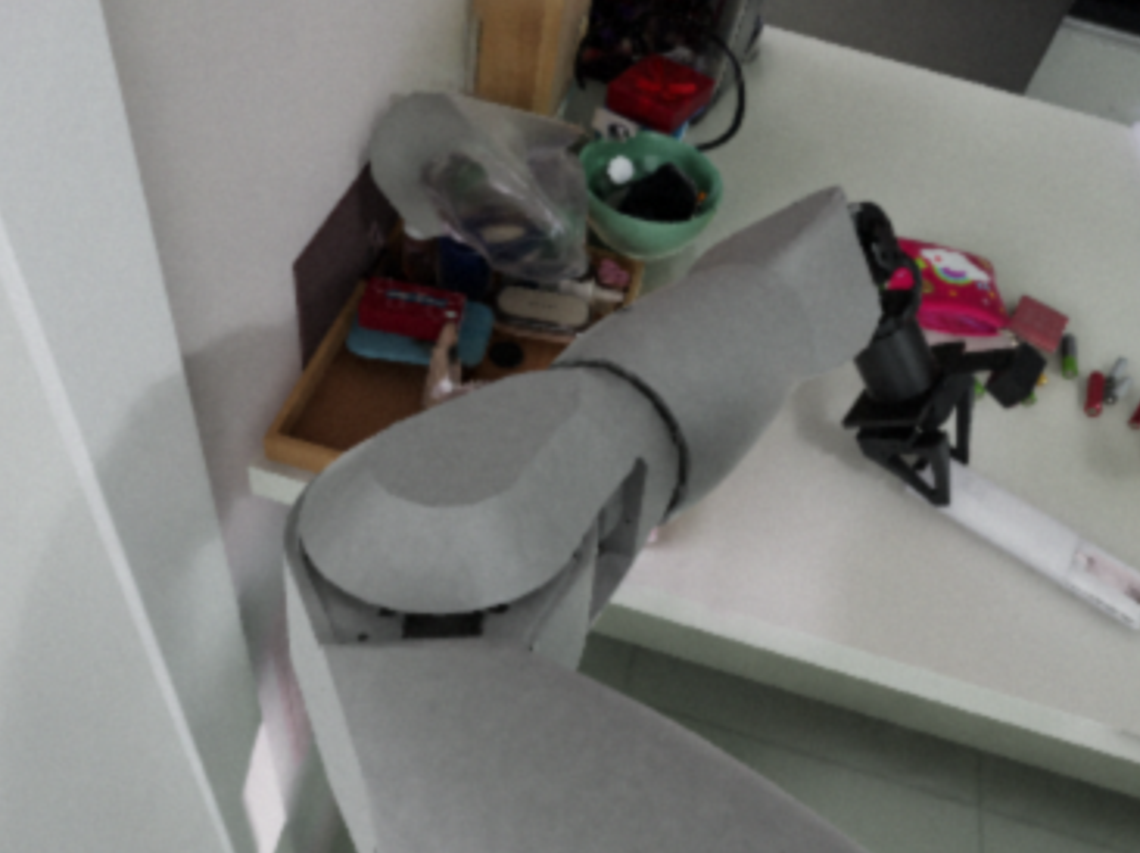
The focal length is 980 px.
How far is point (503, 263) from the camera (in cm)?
77.3
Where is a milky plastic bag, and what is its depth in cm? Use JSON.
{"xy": [521, 188], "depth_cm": 73.1}
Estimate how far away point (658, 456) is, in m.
0.43
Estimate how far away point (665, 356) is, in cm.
46.5
